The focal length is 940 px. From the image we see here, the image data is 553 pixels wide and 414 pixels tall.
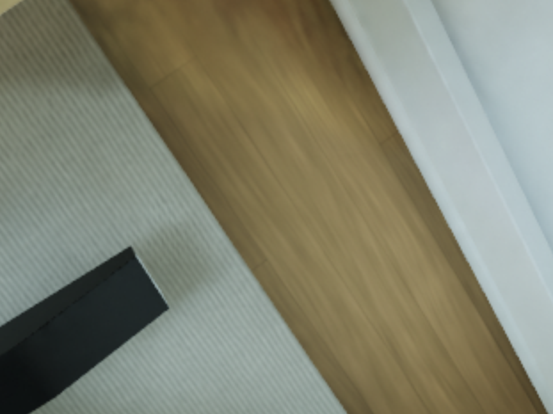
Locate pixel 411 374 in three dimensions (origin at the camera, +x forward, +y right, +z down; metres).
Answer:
(1.161, 0.159, 0.197)

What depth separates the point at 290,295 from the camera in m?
1.066

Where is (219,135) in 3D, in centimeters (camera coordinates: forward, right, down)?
(96.7, -5.8, -7.3)

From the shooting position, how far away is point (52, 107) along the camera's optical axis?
894mm

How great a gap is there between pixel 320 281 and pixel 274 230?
8.8cm

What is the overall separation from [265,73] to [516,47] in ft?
1.029

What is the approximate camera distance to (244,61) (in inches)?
37.27

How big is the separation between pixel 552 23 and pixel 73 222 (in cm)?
51.4

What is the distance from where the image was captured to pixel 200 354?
104.9cm

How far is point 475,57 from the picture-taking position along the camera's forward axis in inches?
31.26

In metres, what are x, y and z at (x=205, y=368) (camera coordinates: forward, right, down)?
(1.058, -0.079, 0.178)

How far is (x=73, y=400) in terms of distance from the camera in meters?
1.018

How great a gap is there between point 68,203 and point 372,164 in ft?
1.088

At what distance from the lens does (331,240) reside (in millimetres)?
1057

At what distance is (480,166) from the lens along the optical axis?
2.924 feet

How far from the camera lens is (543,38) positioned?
661 mm

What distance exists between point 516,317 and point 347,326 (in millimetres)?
199

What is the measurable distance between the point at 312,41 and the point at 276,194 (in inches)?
6.61
